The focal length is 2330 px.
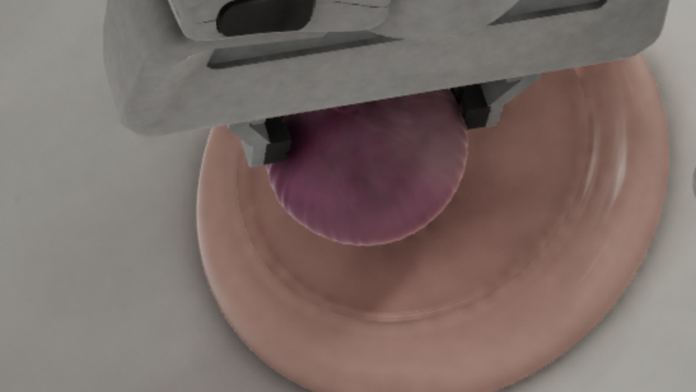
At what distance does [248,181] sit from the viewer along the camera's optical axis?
94.7 centimetres

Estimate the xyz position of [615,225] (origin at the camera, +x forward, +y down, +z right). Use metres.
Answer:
(0.894, 0.011, 0.102)

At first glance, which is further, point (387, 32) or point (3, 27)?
point (3, 27)

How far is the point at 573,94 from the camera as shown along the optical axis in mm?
916

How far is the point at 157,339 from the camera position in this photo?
0.958 meters

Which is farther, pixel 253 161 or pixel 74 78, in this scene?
pixel 74 78

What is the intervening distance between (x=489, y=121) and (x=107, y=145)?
0.200 meters

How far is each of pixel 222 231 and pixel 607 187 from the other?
0.159 metres

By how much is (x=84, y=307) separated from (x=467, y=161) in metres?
0.178

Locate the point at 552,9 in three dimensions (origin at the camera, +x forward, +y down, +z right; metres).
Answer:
(0.814, -0.065, 0.072)

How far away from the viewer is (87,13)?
1.039m

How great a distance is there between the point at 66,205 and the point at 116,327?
65 mm

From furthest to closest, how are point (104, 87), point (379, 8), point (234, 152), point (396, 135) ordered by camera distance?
point (104, 87)
point (234, 152)
point (396, 135)
point (379, 8)

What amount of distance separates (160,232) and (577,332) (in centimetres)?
19.0

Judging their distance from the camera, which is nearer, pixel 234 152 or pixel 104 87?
pixel 234 152

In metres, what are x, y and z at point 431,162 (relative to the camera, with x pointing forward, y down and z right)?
(0.858, -0.012, 0.031)

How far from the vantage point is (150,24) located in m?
0.762

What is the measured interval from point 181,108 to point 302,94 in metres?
0.044

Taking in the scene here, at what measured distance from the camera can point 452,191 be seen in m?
0.870

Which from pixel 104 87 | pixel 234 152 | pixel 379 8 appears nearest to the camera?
pixel 379 8

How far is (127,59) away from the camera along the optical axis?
0.781 m

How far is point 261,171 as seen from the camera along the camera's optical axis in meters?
0.948

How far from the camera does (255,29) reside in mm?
744
